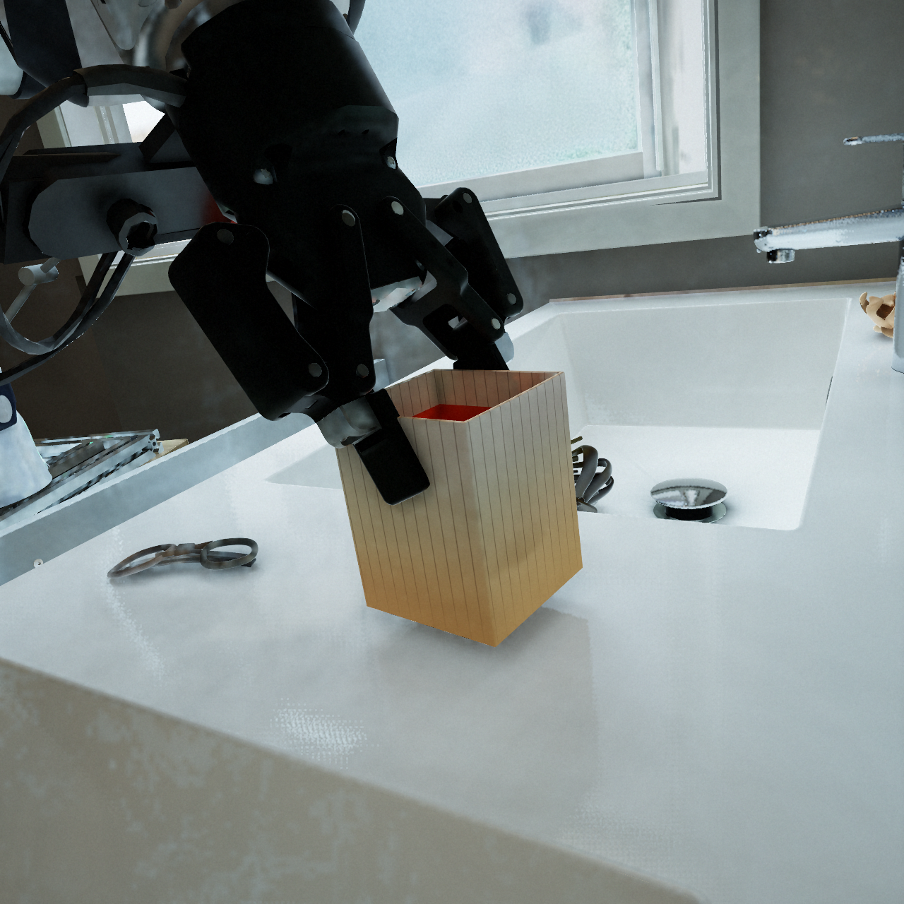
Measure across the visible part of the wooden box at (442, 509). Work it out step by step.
Actual size ≈ 8.8 cm
Edge pixels: (349, 518), (575, 497)
Apparent size = √((575 - 349)² + (518 - 497)²) = 227 px
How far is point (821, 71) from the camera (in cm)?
78.6
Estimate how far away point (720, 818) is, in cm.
19.1
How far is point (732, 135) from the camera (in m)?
0.846
